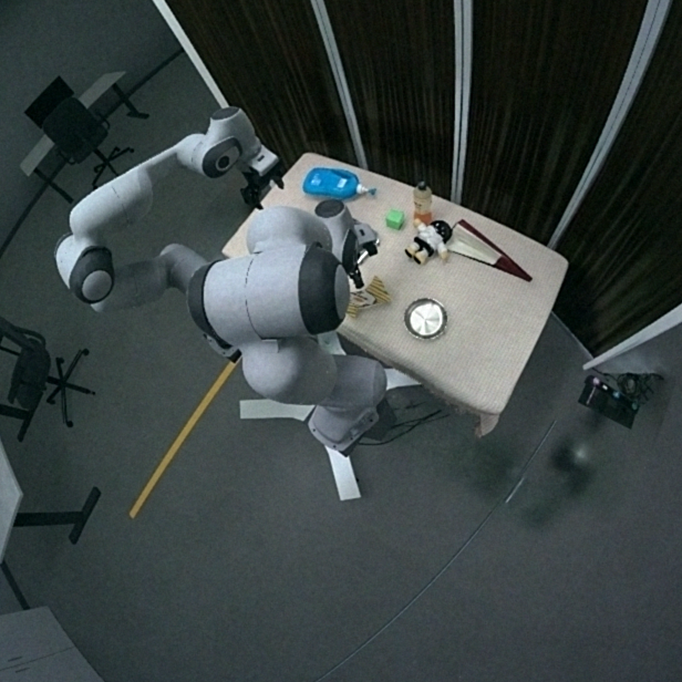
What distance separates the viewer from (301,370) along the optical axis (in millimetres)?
459

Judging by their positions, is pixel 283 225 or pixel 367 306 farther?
pixel 367 306

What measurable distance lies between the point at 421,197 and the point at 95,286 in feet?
3.110

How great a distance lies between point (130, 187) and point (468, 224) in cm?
105.8

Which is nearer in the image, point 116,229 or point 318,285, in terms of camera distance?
point 318,285

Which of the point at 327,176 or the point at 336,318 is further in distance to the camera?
the point at 327,176

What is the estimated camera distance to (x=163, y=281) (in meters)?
0.789

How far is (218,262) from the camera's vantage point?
43.6cm

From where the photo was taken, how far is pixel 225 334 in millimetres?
439

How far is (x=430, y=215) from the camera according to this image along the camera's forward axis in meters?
1.151

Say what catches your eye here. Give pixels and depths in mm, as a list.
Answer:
- plush doll (435, 236): 1109 mm
- blue detergent bottle (330, 185): 1263 mm
- orange drink bottle (419, 200): 1069 mm
- silver plate (431, 324): 1086 mm

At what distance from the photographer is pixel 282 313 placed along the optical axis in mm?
398

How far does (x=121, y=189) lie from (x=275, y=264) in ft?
1.492

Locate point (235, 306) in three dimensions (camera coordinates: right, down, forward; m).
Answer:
(-0.124, -0.041, 0.403)

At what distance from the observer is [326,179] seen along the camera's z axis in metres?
1.271

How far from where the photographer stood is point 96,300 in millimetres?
599

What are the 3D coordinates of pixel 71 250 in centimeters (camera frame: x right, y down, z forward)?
(-55.2, -18.3, 56.2)

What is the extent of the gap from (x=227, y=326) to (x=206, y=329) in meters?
0.038
